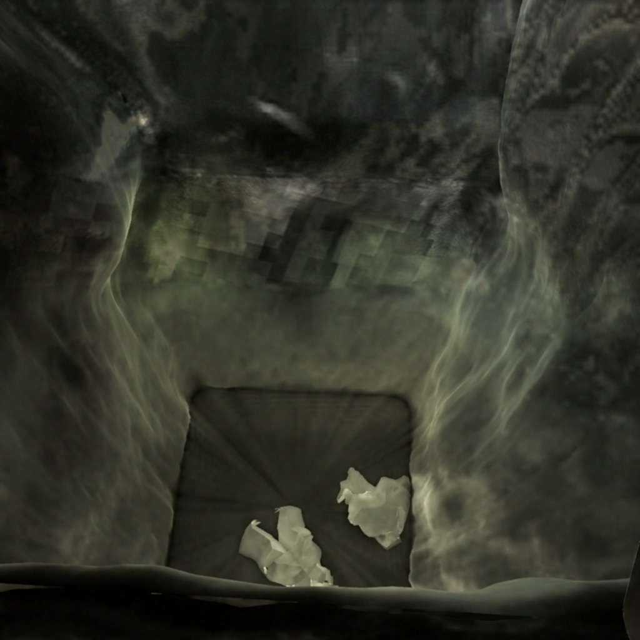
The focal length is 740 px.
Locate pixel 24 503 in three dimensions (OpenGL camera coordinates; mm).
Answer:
(-171, -106, -429)

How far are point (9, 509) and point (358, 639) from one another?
0.352m

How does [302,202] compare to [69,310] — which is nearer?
[69,310]

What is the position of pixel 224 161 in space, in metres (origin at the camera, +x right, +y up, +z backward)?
(-0.064, 0.105, -0.495)

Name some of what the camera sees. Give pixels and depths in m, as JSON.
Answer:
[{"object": "white tissue", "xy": [389, 502], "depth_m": 0.700}]

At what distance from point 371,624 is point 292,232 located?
1.549ft

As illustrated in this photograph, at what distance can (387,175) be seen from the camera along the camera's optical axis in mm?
486

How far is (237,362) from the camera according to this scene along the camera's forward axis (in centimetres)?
74.8

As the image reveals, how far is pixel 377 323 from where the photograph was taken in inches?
27.03

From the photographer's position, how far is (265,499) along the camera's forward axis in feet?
2.416

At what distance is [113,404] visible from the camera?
563mm

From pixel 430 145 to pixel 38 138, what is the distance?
227 millimetres

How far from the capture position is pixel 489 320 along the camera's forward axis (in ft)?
1.703

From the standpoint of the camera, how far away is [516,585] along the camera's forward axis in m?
0.157

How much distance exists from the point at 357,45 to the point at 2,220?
0.689 ft

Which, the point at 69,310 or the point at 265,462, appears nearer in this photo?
the point at 69,310

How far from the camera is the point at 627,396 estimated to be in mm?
300

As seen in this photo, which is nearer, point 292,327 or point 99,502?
point 99,502
